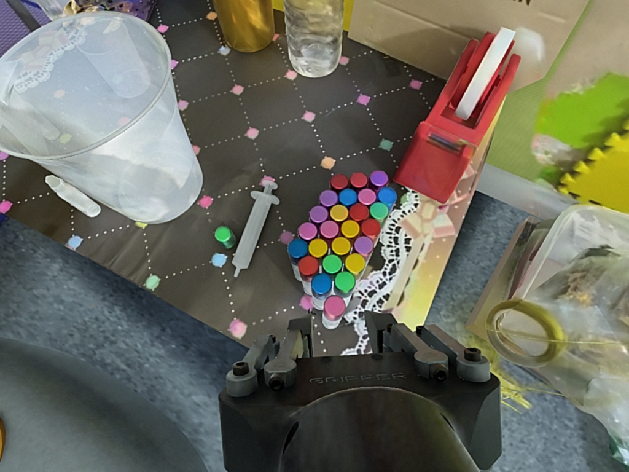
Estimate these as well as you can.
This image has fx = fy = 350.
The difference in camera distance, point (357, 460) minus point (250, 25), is -36.2 cm.
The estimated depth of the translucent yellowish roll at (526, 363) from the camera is 38.8 cm.
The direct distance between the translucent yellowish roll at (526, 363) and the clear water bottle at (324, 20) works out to 43.3 cm.
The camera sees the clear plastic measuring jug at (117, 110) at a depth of 35.0 cm.
